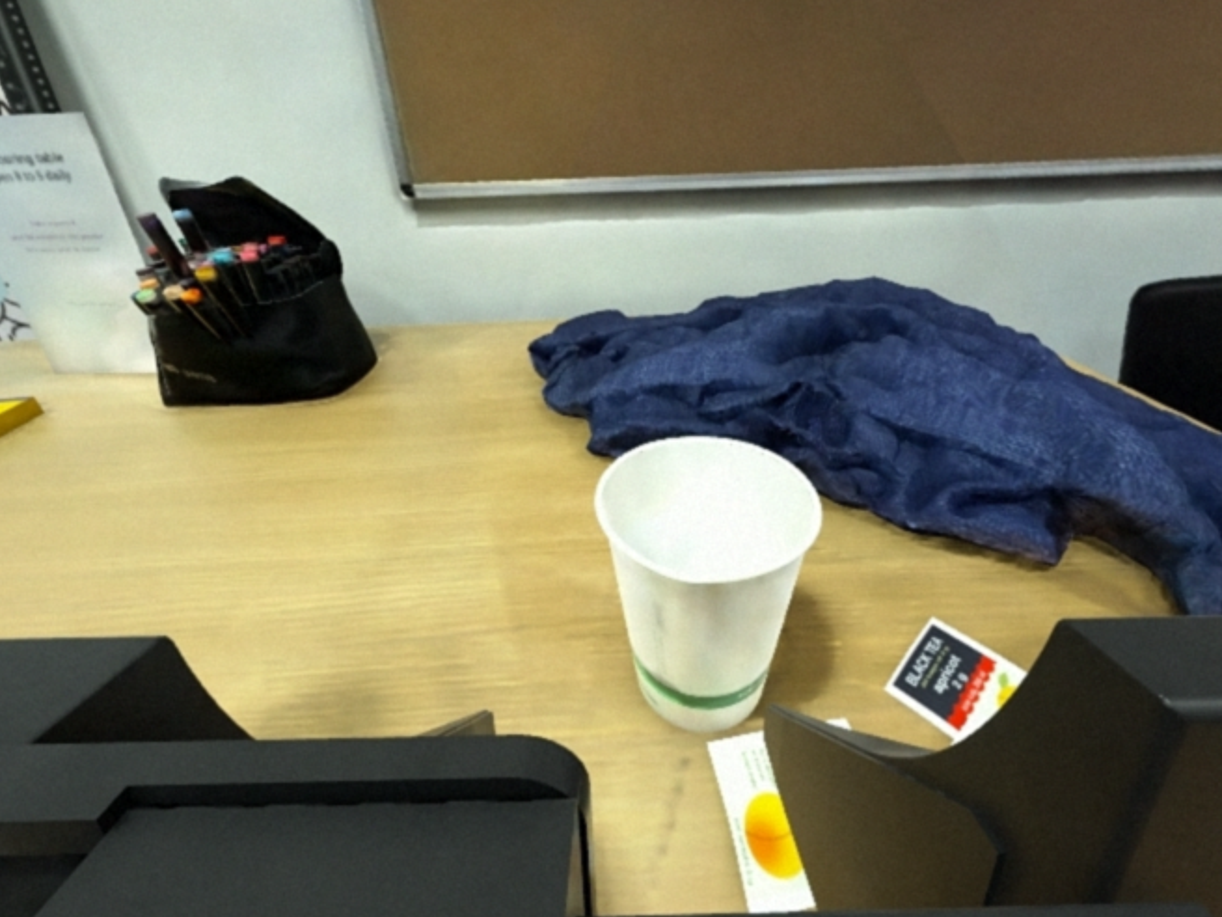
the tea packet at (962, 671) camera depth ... 0.24 metres
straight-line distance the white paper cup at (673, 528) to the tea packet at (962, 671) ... 0.15 metres
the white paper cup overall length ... 0.12 metres
